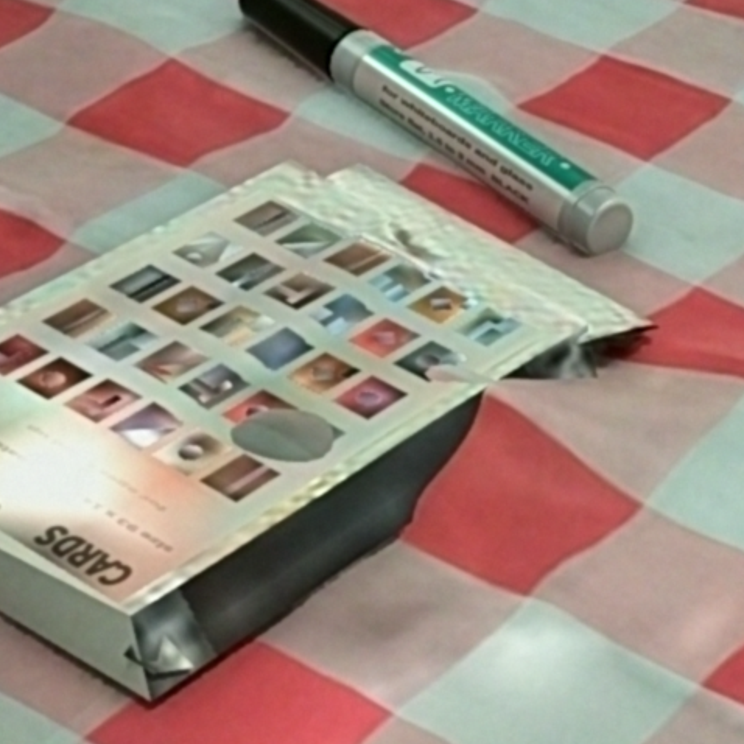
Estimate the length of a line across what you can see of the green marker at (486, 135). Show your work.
Physical size ≈ 1.6 cm
Edge pixels: (464, 169), (500, 115)
Size in pixels = √((500 − 464)² + (169 − 115)²) = 65 px
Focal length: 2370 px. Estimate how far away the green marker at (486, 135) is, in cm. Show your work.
Distance from the camera = focal length × physical size / size in pixels = 2370 × 1.6 / 65 = 58.3 cm
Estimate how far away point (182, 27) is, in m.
0.628
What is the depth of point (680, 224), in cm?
57.3
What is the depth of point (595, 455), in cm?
48.9
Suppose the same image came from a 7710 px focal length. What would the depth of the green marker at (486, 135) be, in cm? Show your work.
Distance from the camera = focal length × physical size / size in pixels = 7710 × 1.6 / 65 = 189.8 cm
